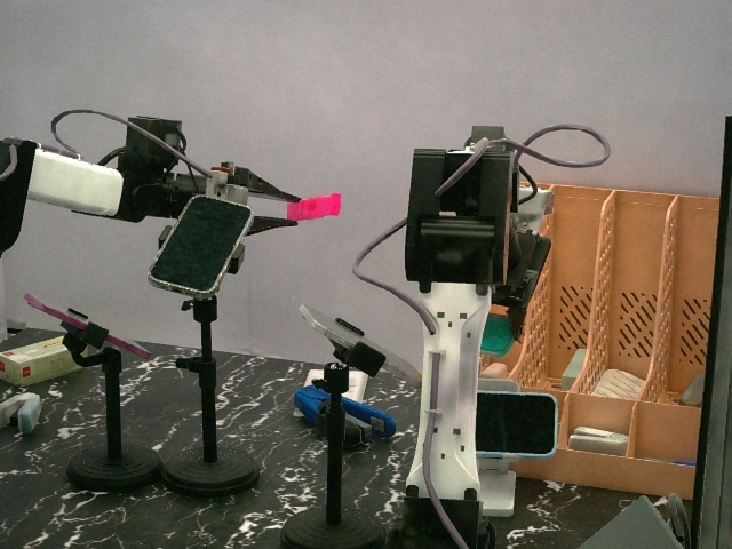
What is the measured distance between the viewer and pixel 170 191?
2.02 meters

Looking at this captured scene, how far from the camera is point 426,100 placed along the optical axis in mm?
2200

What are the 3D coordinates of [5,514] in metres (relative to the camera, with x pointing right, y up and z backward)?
(-0.398, -0.264, -1.843)

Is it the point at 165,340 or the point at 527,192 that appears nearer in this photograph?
the point at 527,192

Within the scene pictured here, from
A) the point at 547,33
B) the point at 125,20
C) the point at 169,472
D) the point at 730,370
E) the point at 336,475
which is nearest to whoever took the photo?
the point at 730,370

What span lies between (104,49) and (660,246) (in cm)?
81.3

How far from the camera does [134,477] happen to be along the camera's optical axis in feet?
6.25

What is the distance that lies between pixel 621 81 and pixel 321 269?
1.621ft

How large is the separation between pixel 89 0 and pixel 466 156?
3.060ft

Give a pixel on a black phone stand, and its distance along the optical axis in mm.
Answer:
(97,475), 1905 mm

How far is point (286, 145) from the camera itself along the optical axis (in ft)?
7.48

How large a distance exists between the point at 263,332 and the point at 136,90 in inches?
15.06

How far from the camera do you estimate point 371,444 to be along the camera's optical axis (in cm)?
204.6

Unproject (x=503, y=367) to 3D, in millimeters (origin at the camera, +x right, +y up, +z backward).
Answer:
(184, -125, -2238)

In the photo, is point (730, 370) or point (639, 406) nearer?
point (730, 370)

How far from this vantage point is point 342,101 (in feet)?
7.34

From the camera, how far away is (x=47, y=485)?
6.294ft

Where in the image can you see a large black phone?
[204, 221]

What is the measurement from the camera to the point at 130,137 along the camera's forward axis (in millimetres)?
2006
